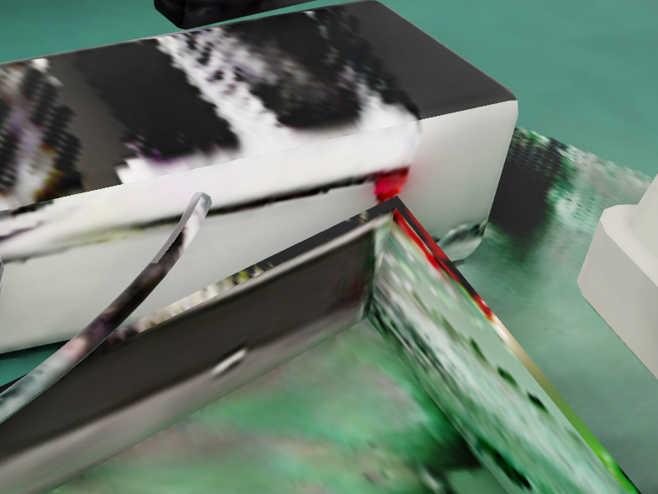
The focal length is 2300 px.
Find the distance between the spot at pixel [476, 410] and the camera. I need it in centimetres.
Somewhere near 46.9 cm.
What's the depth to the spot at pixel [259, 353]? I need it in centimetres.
Estimated at 47.3 cm.
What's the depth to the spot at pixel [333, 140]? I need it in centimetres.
49.4 cm from the camera.
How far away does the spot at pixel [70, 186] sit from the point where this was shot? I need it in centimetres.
About 45.8 cm.
